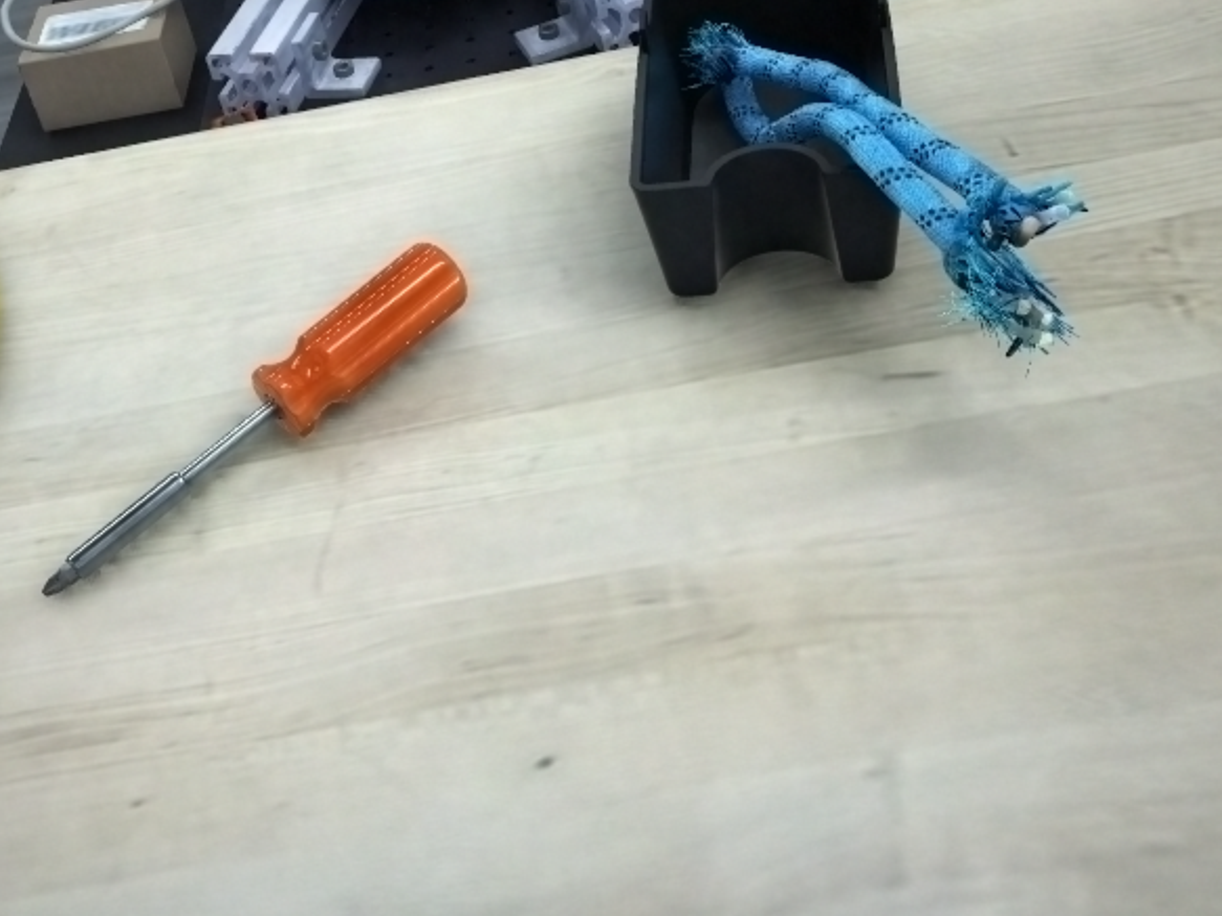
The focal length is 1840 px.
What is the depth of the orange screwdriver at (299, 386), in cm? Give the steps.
Actual size ~ 18.7 cm
Opposite edges: (47, 597), (452, 260)
Apparent size = sqrt((452 - 47)**2 + (597 - 260)**2) = 527 px
Depth = focal length * actual size / apparent size = 1840 * 18.7 / 527 = 65.3 cm
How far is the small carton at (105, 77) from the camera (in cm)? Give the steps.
Actual size ~ 11.3 cm
Opposite edges: (33, 102), (196, 47)
Apparent size = sqrt((196 - 33)**2 + (102 - 47)**2) = 172 px
Depth = focal length * actual size / apparent size = 1840 * 11.3 / 172 = 120.9 cm
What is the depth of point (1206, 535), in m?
0.551
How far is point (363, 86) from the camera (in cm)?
108.5
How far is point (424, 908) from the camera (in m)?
0.505
